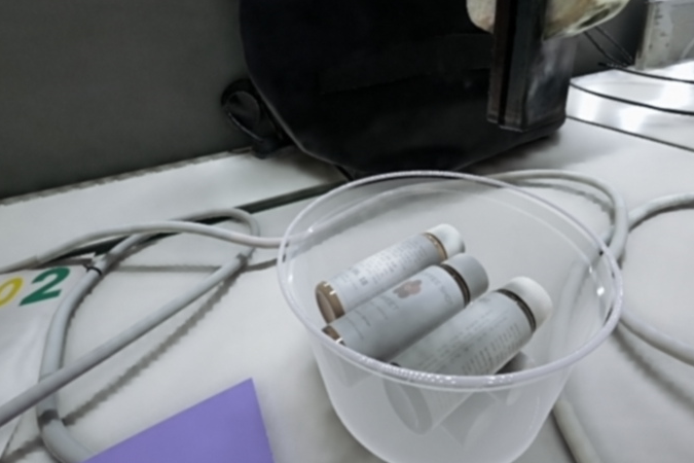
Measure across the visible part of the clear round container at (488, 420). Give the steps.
True size ≈ 11.6 cm
Opposite edges: (302, 210), (558, 395)
Size in pixels = √((558 - 302)² + (395 - 210)²) = 316 px
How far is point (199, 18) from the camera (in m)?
0.38
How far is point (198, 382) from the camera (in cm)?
17.1
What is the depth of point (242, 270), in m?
0.24
